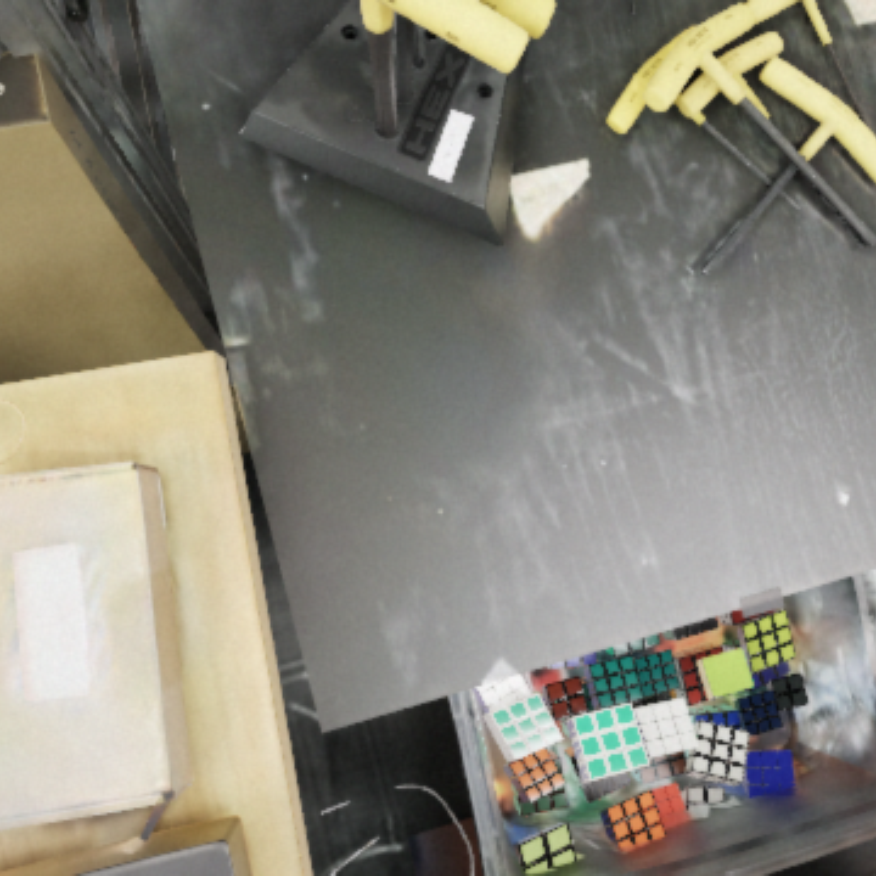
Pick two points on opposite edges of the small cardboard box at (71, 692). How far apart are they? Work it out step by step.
True span ≈ 15.9 cm
Endpoints: (53, 470), (82, 817)
Span in the image = √((82 − 53)² + (817 − 470)²) = 348 px
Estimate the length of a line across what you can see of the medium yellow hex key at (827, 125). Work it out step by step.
True span ≈ 4.0 cm
Endpoints: (800, 153), (846, 107)
Span in the image = √((846 − 800)² + (153 − 107)²) = 65 px
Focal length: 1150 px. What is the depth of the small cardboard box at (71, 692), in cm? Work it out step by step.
Distance from the camera = focal length × true span / span in the image = 1150 × 15.9 / 348 = 52.5 cm
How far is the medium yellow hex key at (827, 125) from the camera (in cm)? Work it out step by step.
Distance from the camera = focal length × true span / span in the image = 1150 × 4.0 / 65 = 70.8 cm
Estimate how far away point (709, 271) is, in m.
0.653
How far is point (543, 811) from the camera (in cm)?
128.4
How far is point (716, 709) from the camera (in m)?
1.347
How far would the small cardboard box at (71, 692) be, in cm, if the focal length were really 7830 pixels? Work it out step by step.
Distance from the camera = focal length × true span / span in the image = 7830 × 15.9 / 348 = 357.8 cm
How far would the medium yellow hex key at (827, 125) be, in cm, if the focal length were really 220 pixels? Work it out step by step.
Distance from the camera = focal length × true span / span in the image = 220 × 4.0 / 65 = 13.5 cm
